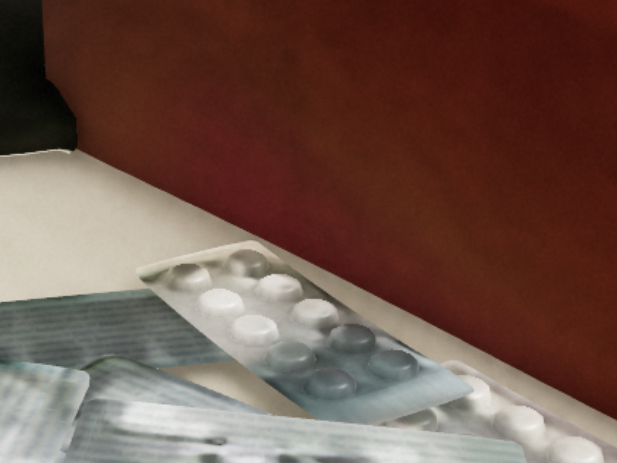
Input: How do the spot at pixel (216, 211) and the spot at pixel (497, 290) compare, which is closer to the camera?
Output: the spot at pixel (497, 290)
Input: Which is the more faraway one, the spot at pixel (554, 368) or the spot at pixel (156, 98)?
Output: the spot at pixel (156, 98)
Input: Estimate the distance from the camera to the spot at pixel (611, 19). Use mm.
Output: 261 mm
